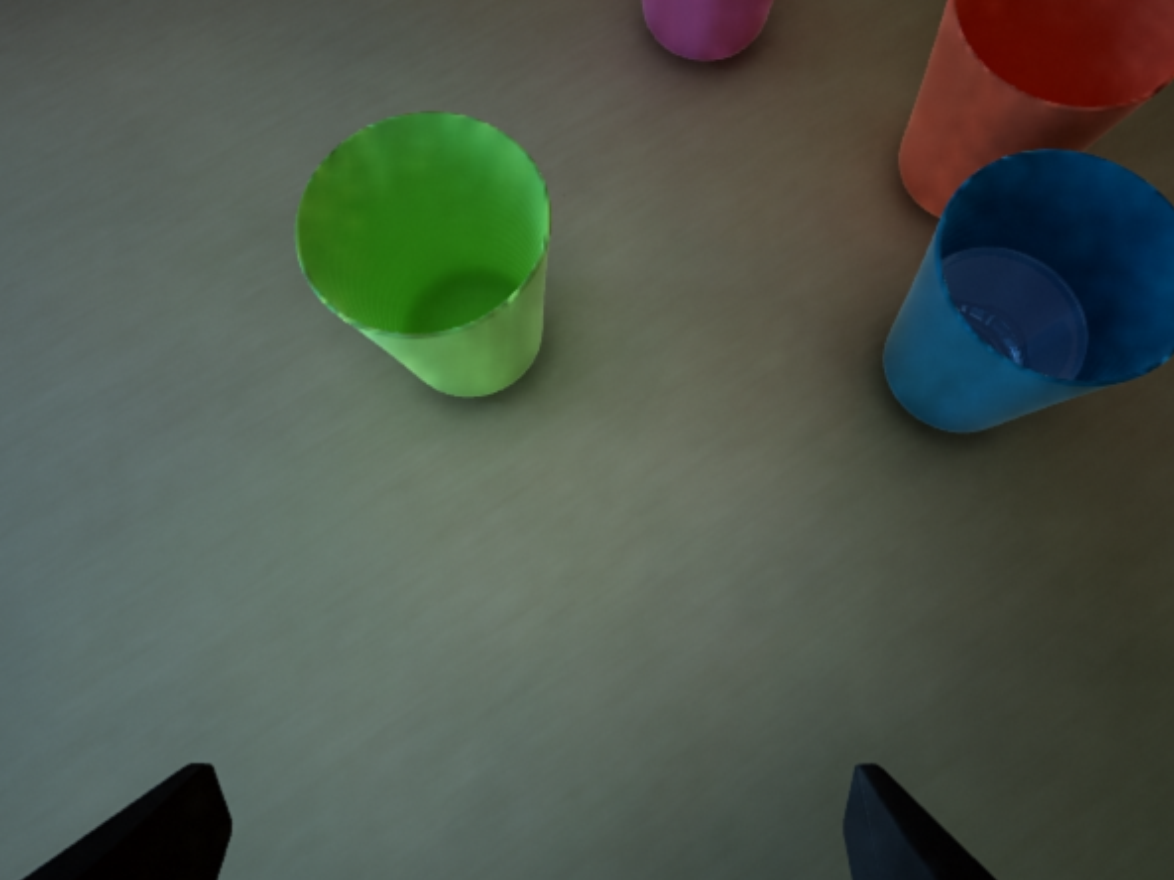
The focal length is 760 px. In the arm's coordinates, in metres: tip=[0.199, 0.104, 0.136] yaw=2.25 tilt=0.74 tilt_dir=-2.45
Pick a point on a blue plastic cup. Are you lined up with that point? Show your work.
Blue plastic cup: pixel (1089, 304)
Spot straight below the gripper: (587, 715)
Error right in the image ~ 0.174 m
Error up in the image ~ 0.138 m
Image right, in the arm's axes = (cos(yaw), sin(yaw)) = (cos(2.25), sin(2.25)) = (-0.628, 0.778)
Image up, in the arm's axes = (-sin(yaw), cos(yaw)) = (-0.778, -0.628)
Move = error right * image right + error up * image up = 0.174 * (-0.628, 0.778) + 0.138 * (-0.778, -0.628) = (-0.217, 0.049) m
Goal = tip + move = (0.199, 0.104) + (-0.217, 0.049) = (-0.018, 0.153) m
Length of the move = sqrt((-0.217)**2 + 0.049**2) = 0.222 m
Lined up (within 0.02 m)? 0.222 >= 0.02, so no
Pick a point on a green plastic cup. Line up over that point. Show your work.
Green plastic cup: pixel (455, 240)
Spot straight below the gripper: (587, 715)
Error right in the image ~ -0.051 m
Error up in the image ~ 0.175 m
Image right, in the arm's axes = (cos(yaw), sin(yaw)) = (cos(2.25), sin(2.25)) = (-0.628, 0.778)
Image up, in the arm's axes = (-sin(yaw), cos(yaw)) = (-0.778, -0.628)
Move = error right * image right + error up * image up = -0.051 * (-0.628, 0.778) + 0.175 * (-0.778, -0.628) = (-0.104, -0.150) m
Goal = tip + move = (0.199, 0.104) + (-0.104, -0.150) = (0.095, -0.046) m
Length of the move = sqrt((-0.104)**2 + (-0.150)**2) = 0.183 m
Lined up before moving (within 0.02 m)? 0.183 >= 0.02, so no
